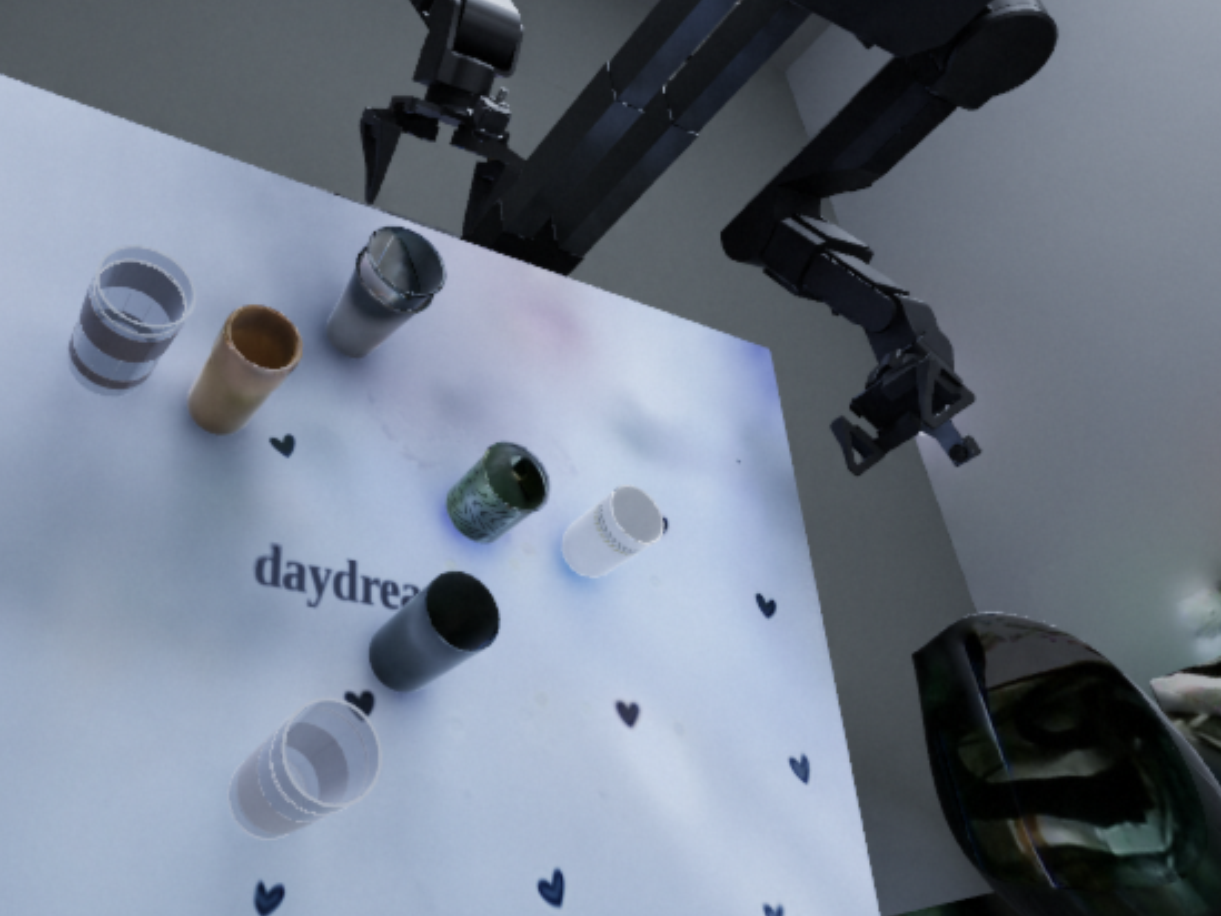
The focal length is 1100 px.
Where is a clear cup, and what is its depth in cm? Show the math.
Position in the image: (136, 279)
Opposite edges: (93, 391), (163, 251)
Size in the image = sqrt((163 - 93)^2 + (391 - 251)^2) = 157 px
Actual size ≈ 13.6 cm
Depth = focal length * actual size / size in the image = 1100 * 13.6 / 157 = 95.3 cm
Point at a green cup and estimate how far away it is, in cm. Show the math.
Position in the image: (523, 479)
Opposite edges: (460, 532), (536, 456)
Size in the image = sqrt((536 - 460)^2 + (532 - 456)^2) = 107 px
Actual size ≈ 10.3 cm
Depth = focal length * actual size / size in the image = 1100 * 10.3 / 107 = 105.9 cm
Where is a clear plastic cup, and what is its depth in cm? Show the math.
Position in the image: (319, 752)
Opposite edges: (269, 735), (339, 811)
Size in the image = sqrt((339 - 269)^2 + (811 - 735)^2) = 103 px
Actual size ≈ 7.4 cm
Depth = focal length * actual size / size in the image = 1100 * 7.4 / 103 = 79.0 cm
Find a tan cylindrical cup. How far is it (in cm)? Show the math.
Position in the image: (227, 385)
Opposite edges: (209, 354), (277, 388)
Size in the image = sqrt((277 - 209)^2 + (388 - 354)^2) = 76 px
Actual size ≈ 6.5 cm
Depth = focal length * actual size / size in the image = 1100 * 6.5 / 76 = 94.1 cm
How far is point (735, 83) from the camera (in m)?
1.41
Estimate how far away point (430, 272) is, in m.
1.07
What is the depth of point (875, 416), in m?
1.25
